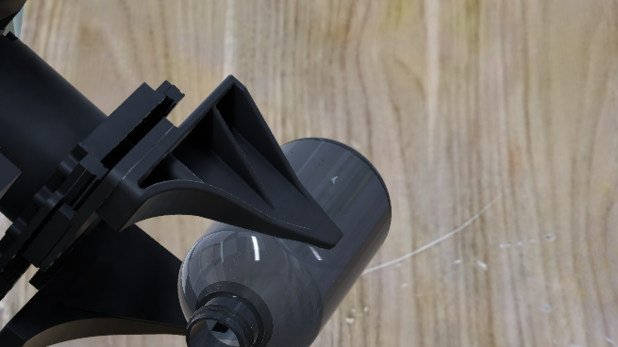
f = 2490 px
Length of the straight line joining pixel 321,3 and the translucent grey bottle at 275,324?
A) 0.15 m
B) 0.37 m
C) 0.24 m
B) 0.37 m
Depth to pixel 428,235, please.
A) 1.23 m
B) 0.80 m
C) 1.87 m
A) 1.23 m
Which one is closer up, the translucent grey bottle at 275,324 or pixel 309,62?
A) the translucent grey bottle at 275,324
B) pixel 309,62
A) the translucent grey bottle at 275,324
ok so pixel 59,216 and pixel 581,151, which one is further away from the camera in this shot
A) pixel 59,216
B) pixel 581,151
B) pixel 581,151
